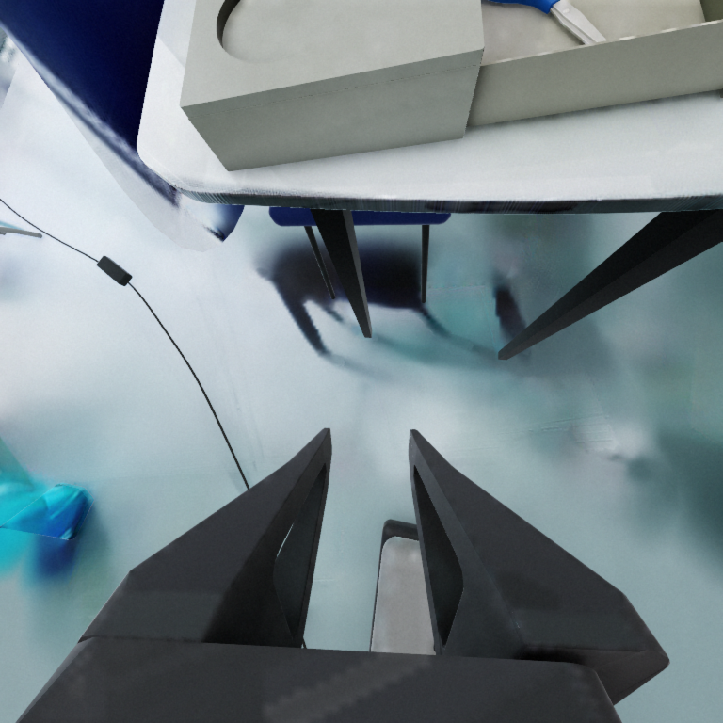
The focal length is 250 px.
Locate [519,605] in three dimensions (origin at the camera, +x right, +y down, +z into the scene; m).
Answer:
(0.023, 0.035, 0.036)

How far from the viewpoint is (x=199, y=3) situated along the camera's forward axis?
169 mm

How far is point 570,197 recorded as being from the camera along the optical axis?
15.4 cm

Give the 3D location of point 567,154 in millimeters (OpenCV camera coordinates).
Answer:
(131, -131, 158)

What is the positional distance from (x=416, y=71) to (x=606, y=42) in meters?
0.10

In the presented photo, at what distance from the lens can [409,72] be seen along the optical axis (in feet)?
0.45

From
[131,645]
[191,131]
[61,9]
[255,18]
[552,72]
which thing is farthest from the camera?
[61,9]

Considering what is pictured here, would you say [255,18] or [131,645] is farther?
[255,18]

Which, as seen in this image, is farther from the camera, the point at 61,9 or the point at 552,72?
the point at 61,9

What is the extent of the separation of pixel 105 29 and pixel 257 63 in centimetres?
29.3

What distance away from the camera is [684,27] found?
124mm

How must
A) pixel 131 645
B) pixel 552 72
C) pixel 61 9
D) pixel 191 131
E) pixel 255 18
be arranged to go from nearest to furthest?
1. pixel 131 645
2. pixel 552 72
3. pixel 255 18
4. pixel 191 131
5. pixel 61 9

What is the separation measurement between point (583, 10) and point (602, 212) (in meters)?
0.14

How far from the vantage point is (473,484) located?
0.218 ft

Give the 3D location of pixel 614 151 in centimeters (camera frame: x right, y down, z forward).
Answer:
(15.6, -13.0, 15.4)

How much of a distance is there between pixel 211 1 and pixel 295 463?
11.74 inches

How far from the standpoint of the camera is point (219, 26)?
0.17 m

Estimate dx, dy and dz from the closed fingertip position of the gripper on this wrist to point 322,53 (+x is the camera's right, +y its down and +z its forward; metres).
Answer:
(-0.026, -0.214, 0.031)

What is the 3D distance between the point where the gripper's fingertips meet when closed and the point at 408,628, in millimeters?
753

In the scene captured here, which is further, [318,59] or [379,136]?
[379,136]

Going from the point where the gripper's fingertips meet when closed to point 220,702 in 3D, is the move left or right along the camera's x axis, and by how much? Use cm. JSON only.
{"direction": "left", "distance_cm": 2.0}

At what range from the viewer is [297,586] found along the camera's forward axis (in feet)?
0.26

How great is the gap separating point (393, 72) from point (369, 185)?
2.12 inches

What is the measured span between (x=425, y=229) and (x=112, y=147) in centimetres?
52.0

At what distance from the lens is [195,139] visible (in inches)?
8.30

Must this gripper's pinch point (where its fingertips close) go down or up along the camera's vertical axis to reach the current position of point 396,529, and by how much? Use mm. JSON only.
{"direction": "down", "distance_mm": 436}

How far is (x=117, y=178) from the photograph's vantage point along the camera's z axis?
27.8 centimetres
